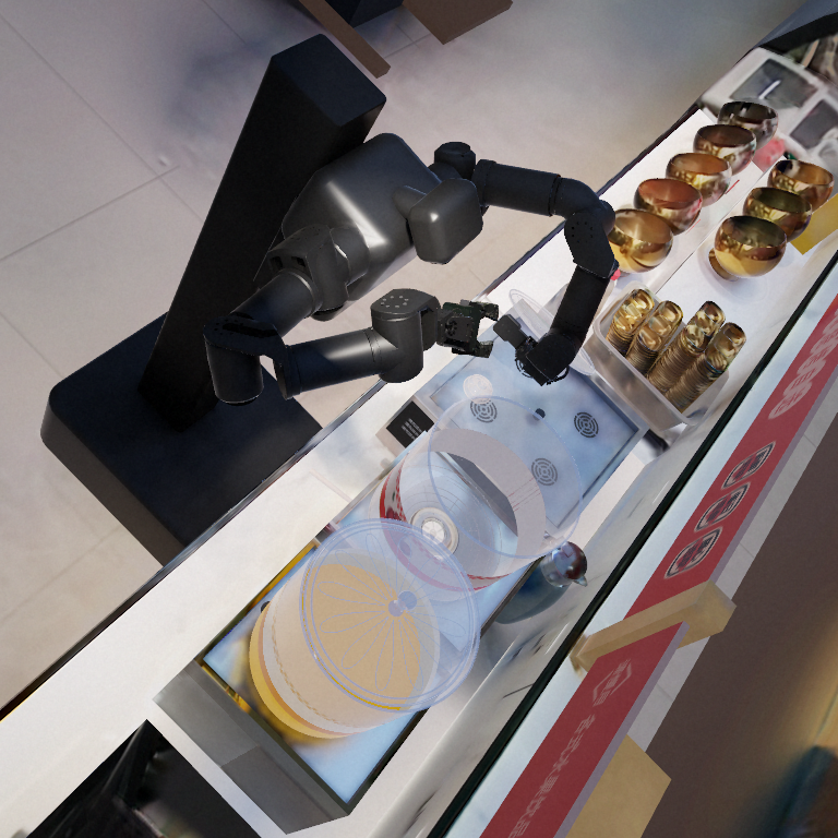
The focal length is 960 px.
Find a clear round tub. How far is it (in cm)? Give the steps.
Pixel: (514, 491)
Opposite edges: (422, 438), (550, 552)
Span in pixels = sqrt((550 - 422)^2 + (552 - 438)^2) = 171 px
True span: about 31.1 cm
Depth = focal length * true span / span in pixels = 960 * 31.1 / 171 = 174.6 cm
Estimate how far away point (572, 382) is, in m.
2.454
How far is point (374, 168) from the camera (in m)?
1.781
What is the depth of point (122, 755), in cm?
155.9
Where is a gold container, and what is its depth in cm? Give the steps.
Pixel: (706, 178)
Opposite edges: (677, 153), (726, 194)
Span in pixels = sqrt((726 - 677)^2 + (194 - 153)^2) = 64 px
True span: about 21.8 cm
Depth = focal length * true span / span in pixels = 960 * 21.8 / 64 = 327.0 cm
